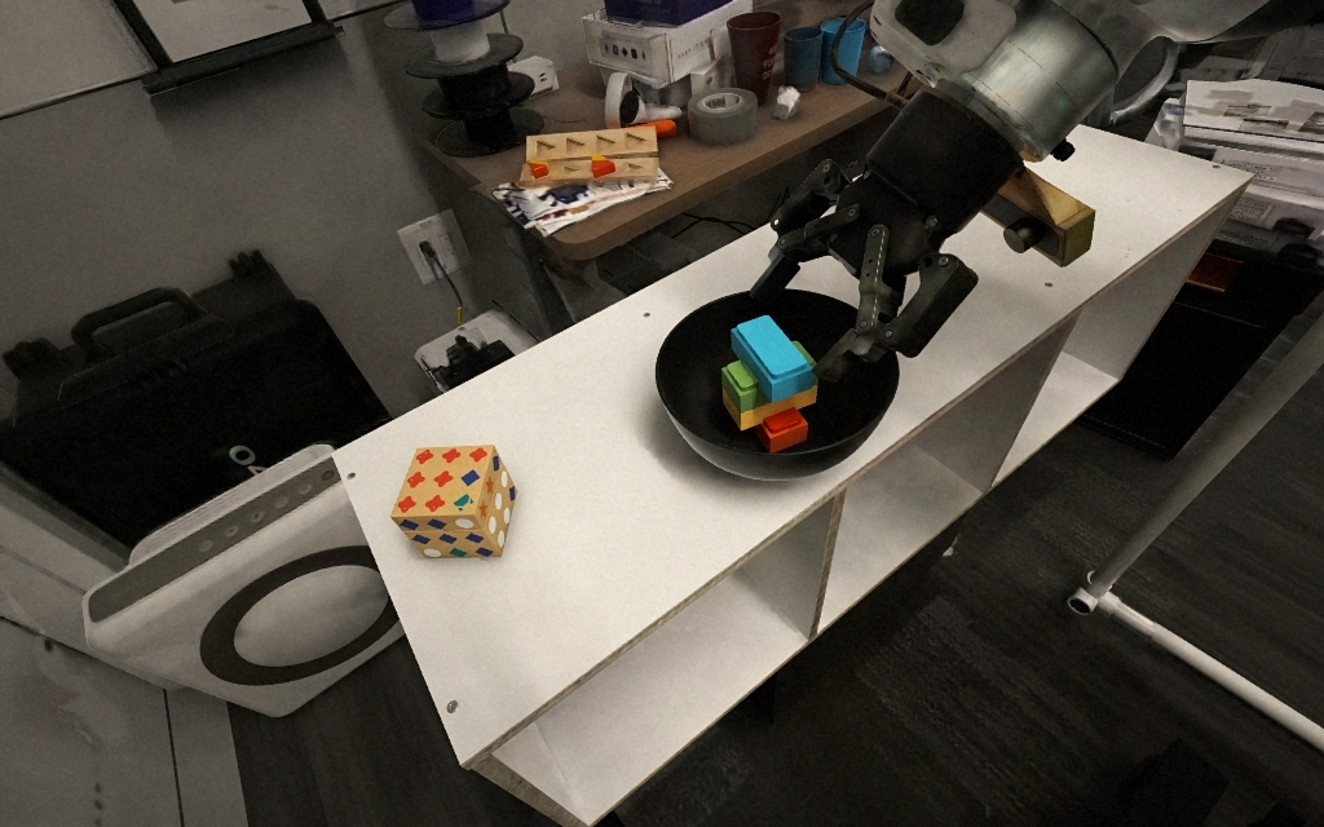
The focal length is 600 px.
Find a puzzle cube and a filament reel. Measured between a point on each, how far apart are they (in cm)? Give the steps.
Puzzle cube: pixel (480, 491), depth ≈ 39.6 cm
Filament reel: pixel (507, 124), depth ≈ 109.7 cm
Offset in the image plane ≈ 60.3 cm
Depth offset = 109.7 − 39.6 = 70.1 cm
Total distance = √(offset in the image plane² + depth offset²) = √(60.3² + 70.1²) = 92.5 cm
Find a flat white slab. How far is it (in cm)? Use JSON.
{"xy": [1287, 115], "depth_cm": 99.5}
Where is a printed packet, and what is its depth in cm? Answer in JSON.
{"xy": [544, 211], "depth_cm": 89.4}
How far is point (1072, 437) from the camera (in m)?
1.438
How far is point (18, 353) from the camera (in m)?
0.997
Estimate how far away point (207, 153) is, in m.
1.045
